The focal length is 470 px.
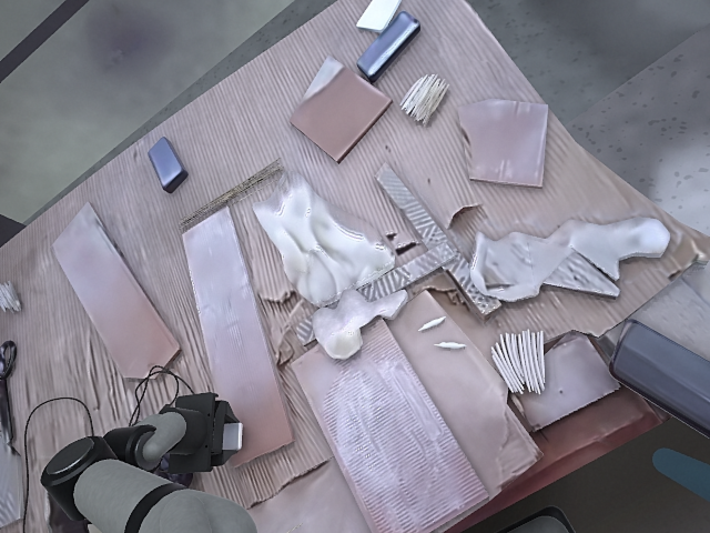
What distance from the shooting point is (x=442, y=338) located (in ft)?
2.30

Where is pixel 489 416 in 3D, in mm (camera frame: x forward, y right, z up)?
(645, 184, -205)

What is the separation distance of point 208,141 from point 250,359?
49.9 centimetres

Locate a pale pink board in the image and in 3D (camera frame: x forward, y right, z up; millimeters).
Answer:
(82,257), at (1013, -585, 20)

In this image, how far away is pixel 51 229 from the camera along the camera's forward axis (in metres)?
1.11

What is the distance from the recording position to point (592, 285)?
648mm

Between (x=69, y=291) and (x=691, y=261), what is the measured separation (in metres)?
1.12

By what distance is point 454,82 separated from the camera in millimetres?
851

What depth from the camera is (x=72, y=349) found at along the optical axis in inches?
37.24

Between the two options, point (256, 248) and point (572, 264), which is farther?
point (256, 248)

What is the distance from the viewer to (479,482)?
60.7cm

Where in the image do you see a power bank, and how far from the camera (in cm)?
(165, 158), 100.0 cm

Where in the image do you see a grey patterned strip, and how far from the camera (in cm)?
(437, 253), 73.3 cm

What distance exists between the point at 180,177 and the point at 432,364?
644mm

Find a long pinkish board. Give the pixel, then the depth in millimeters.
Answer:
[227, 275], 853 millimeters

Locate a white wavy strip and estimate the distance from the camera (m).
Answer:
(505,258), 0.704 m

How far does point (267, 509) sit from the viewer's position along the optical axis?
705 millimetres

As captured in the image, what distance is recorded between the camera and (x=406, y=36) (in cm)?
89.7

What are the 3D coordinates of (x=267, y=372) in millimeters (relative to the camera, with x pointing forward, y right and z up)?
(761, -140, -171)

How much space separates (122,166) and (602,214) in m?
0.99

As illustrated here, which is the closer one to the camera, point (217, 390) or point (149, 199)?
point (217, 390)

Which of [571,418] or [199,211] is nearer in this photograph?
[571,418]
